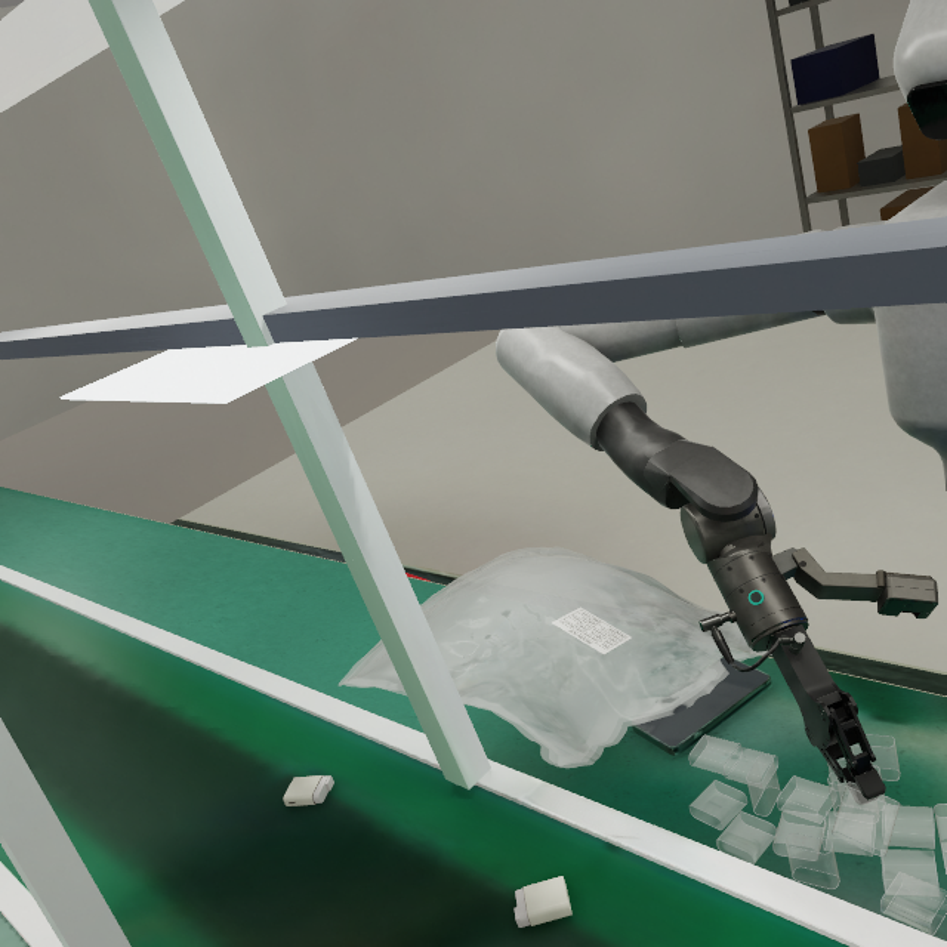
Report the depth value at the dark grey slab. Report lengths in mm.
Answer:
1101 mm.
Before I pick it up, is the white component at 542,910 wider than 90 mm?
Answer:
No.
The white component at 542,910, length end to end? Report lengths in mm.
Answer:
53 mm.
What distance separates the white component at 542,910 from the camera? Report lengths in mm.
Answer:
913 mm.
